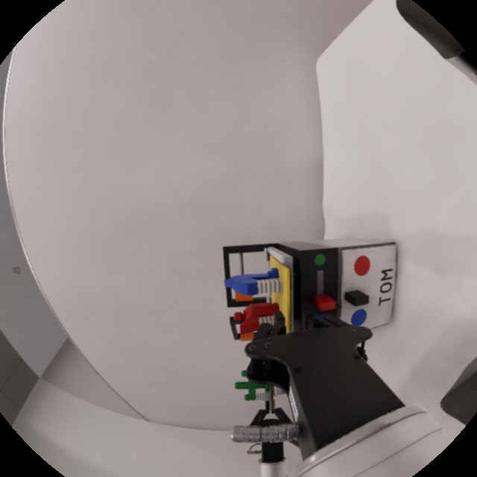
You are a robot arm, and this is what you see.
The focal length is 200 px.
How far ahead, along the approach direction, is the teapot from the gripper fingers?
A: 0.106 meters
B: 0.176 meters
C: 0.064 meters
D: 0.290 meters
C: 0.064 meters
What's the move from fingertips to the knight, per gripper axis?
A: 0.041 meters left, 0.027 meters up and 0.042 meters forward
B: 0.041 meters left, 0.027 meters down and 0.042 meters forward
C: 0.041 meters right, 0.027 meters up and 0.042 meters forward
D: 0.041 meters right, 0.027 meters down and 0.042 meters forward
A: 0.041 meters left, 0.027 meters up and 0.042 meters forward
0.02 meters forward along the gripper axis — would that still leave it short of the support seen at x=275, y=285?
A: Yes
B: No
A: Yes
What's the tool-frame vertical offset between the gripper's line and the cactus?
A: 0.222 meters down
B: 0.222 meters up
A: 0.222 meters down
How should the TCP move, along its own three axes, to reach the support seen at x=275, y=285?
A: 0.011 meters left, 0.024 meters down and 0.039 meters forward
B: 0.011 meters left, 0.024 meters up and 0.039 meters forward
B: 0.011 meters left, 0.024 meters up and 0.039 meters forward
